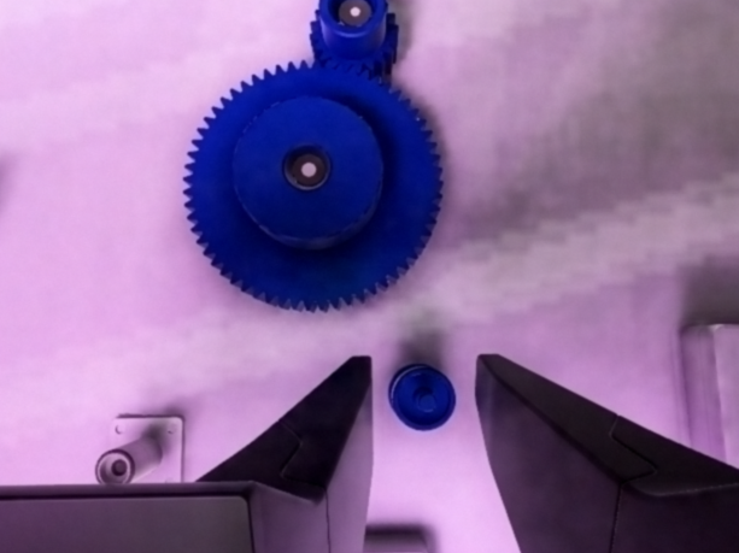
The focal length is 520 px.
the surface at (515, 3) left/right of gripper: right
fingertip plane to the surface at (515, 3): 2.4 in
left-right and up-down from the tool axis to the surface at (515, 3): 1.1 in right; 3.2 in up
